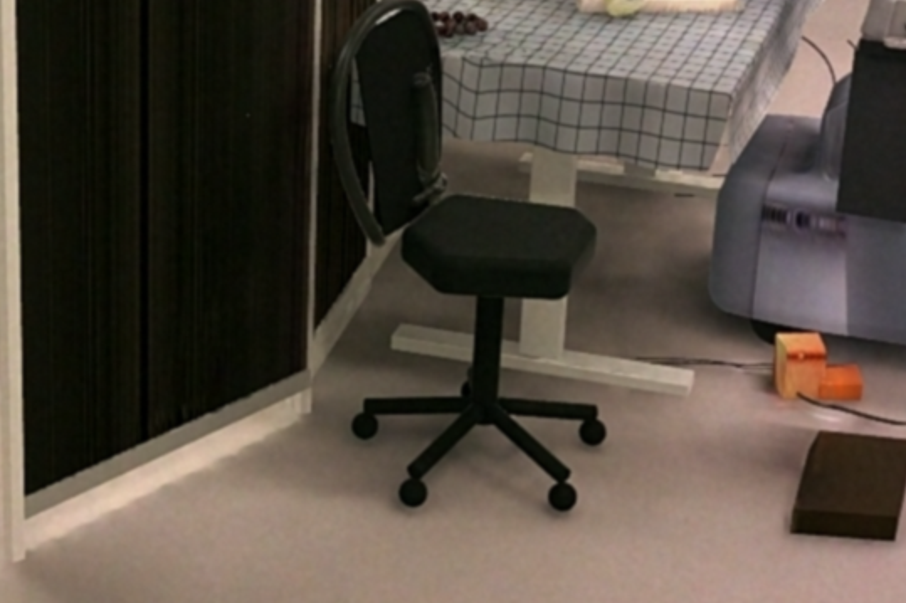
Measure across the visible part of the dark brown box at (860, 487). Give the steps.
Actual span ≈ 18.0 cm
Edges: (800, 481), (905, 492)
Span in the image = sqrt((905 - 800)^2 + (492 - 481)^2) = 106 px
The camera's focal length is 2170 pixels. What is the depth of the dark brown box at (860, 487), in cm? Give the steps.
Distance from the camera = focal length * actual span / span in the image = 2170 * 18.0 / 106 = 368.5 cm
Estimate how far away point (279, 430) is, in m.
4.00
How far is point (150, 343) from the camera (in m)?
3.69
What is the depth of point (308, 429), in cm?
400.6
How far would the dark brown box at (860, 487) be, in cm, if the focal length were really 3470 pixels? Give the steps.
Distance from the camera = focal length * actual span / span in the image = 3470 * 18.0 / 106 = 589.2 cm
